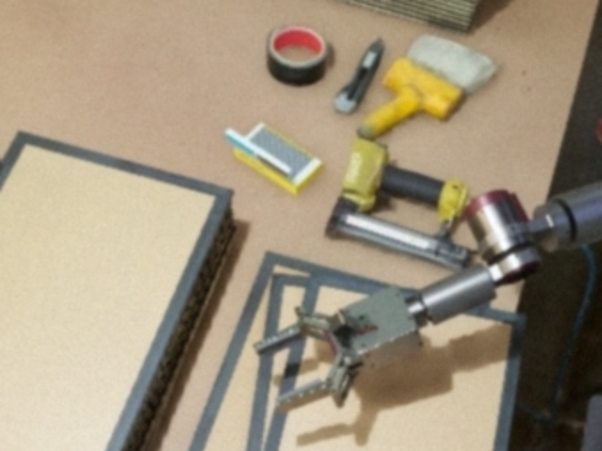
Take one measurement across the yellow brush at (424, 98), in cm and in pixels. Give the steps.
True size ≈ 12.3 cm
Edges: (391, 67), (445, 117)
Apparent size = sqrt((445 - 391)^2 + (117 - 67)^2) = 74 px
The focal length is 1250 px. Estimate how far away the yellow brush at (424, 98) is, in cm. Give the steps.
Distance = focal length * true size / apparent size = 1250 * 12.3 / 74 = 207.8 cm
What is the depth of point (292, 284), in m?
1.737
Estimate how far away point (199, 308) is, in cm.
169.4
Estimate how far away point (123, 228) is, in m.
1.664
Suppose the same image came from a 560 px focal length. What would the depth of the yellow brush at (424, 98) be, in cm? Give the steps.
Distance = focal length * true size / apparent size = 560 * 12.3 / 74 = 93.1 cm
